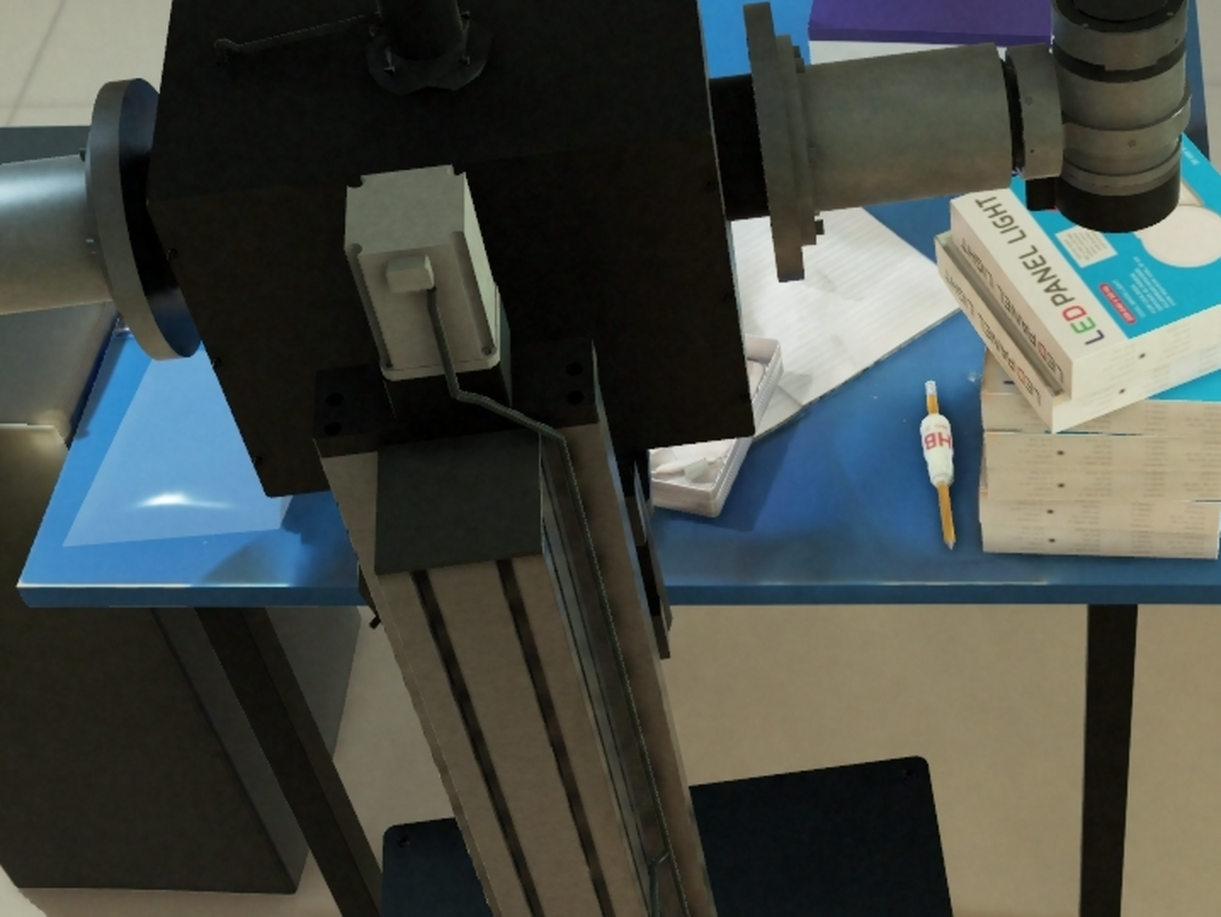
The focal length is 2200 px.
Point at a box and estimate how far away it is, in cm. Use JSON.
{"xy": [1130, 546], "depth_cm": 163.5}
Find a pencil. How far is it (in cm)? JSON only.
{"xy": [942, 441], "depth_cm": 170.0}
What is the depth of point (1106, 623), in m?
1.812
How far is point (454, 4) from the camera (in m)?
1.140
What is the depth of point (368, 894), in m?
2.209
